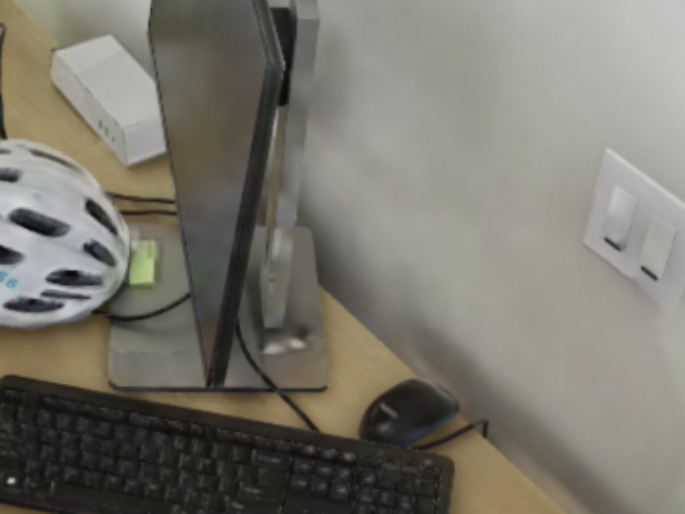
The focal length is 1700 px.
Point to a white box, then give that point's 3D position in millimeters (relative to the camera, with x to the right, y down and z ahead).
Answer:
(120, 122), at (-250, -151, 1919)

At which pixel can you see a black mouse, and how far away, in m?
[404, 415], 1.667 m

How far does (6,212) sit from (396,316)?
45.3 cm

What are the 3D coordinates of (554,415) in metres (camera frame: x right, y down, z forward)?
(0.215, 0.160, 1.730)

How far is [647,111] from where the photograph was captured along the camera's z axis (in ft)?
4.788

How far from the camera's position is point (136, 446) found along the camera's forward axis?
161.7cm

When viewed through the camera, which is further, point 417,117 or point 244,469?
point 417,117

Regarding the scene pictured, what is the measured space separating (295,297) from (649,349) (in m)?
0.411

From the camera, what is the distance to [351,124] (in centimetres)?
181.6

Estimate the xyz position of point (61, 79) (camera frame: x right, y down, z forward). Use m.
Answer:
(-0.333, -0.211, 2.016)

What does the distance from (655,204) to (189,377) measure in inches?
20.11

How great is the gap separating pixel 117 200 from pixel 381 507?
20.39 inches

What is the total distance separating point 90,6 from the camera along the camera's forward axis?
2.173 metres

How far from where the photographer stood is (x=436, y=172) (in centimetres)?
172.9

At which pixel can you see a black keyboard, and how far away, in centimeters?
[183,480], 159.6 centimeters

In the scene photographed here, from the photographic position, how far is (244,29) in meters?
1.342

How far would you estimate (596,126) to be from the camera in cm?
151.7

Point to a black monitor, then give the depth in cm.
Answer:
(227, 128), 140.7 cm

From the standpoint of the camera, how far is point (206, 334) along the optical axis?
149.1 cm
